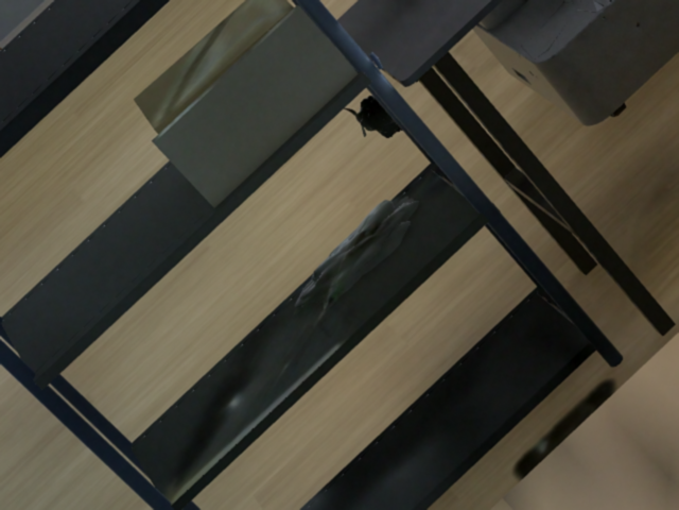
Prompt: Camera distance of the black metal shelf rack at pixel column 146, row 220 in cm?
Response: 414

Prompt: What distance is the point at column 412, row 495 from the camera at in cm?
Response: 439

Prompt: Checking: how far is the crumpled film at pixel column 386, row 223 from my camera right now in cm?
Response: 435

